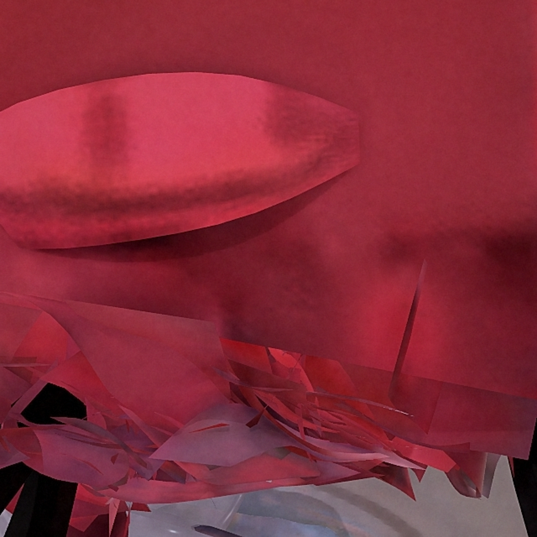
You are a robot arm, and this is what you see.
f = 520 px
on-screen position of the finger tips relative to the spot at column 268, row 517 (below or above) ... above
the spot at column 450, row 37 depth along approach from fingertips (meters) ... 0.006
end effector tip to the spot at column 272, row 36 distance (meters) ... 0.069
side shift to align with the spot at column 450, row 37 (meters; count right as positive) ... 0.021
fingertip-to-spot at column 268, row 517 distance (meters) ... 0.087
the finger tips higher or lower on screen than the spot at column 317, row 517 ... higher
